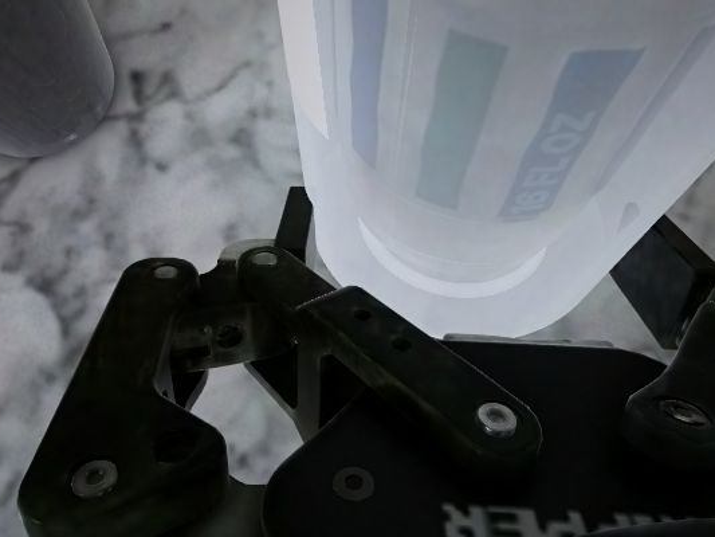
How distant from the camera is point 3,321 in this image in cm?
20.4

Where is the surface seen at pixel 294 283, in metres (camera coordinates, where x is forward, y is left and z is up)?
(0.106, 0.012, -0.003)

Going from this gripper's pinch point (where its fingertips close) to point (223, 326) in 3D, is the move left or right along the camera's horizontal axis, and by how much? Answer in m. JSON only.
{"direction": "left", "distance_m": 0.057}

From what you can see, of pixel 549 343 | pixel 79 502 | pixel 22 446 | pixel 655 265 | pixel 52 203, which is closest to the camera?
pixel 79 502

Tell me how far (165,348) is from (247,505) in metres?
0.03

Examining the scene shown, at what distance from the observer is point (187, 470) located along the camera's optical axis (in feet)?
0.23

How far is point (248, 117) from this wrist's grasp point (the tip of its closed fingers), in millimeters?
101

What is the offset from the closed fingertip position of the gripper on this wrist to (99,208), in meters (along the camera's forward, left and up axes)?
(0.045, 0.127, 0.005)

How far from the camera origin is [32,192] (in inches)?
8.51

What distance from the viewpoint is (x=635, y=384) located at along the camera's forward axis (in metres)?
0.09

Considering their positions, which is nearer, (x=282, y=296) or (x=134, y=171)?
(x=282, y=296)

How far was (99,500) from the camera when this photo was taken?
0.07 meters

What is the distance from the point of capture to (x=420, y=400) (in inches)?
3.05

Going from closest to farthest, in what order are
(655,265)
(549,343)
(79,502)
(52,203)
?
1. (79,502)
2. (549,343)
3. (655,265)
4. (52,203)

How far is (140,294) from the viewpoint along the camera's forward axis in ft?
0.33

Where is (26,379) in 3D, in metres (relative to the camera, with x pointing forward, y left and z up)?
(0.200, 0.117, -0.039)

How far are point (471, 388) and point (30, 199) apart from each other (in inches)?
7.87

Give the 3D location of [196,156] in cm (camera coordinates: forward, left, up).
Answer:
(22.1, 6.2, 4.3)

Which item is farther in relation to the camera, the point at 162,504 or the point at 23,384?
the point at 23,384

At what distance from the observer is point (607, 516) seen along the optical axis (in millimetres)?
70

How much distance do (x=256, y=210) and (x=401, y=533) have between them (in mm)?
165

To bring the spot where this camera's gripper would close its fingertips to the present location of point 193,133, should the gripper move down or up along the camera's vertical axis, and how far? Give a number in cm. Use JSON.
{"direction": "up", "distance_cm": 3.5}

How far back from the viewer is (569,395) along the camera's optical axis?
8.8 centimetres

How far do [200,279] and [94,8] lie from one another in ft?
0.59

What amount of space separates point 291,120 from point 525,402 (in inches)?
6.60

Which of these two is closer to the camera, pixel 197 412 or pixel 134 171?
pixel 197 412
